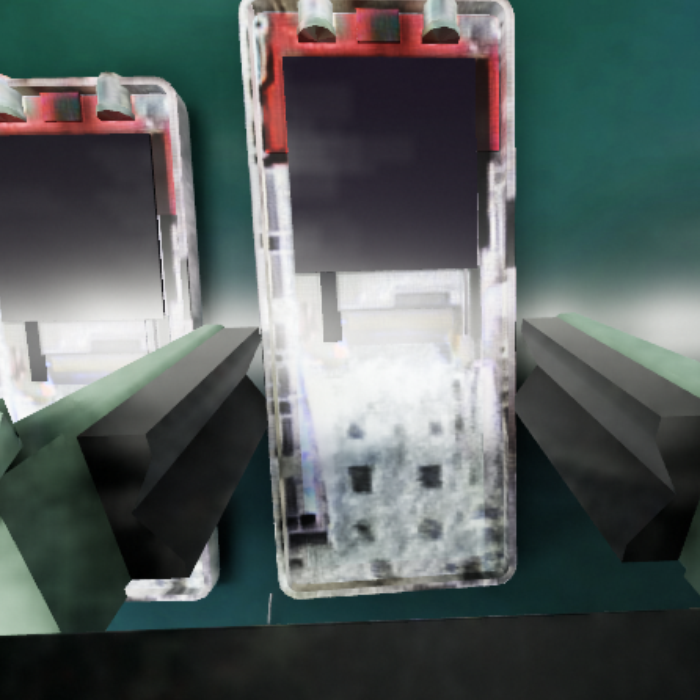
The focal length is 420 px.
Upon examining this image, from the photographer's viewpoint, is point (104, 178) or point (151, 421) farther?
point (104, 178)

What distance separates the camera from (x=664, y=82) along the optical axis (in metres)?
0.115

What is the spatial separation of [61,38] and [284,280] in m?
0.089

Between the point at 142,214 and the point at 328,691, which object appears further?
the point at 142,214

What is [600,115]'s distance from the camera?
0.380 feet

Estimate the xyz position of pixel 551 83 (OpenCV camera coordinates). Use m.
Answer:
(0.054, -0.066, 0.117)

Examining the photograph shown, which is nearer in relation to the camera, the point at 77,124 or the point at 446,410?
the point at 446,410

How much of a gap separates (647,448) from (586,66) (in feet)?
0.365

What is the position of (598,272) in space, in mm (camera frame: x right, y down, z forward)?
(69, -19, 114)

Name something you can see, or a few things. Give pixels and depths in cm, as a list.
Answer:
- partly assembled phone (327, 107): 10.1 cm

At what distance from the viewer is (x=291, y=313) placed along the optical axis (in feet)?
0.330

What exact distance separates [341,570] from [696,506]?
0.251ft

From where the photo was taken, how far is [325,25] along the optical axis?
0.324 ft

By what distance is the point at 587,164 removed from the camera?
11.6 centimetres

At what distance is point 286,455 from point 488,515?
2.03 inches

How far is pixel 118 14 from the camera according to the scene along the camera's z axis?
12.8cm

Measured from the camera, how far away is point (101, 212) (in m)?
0.118

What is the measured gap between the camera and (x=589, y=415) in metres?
0.067
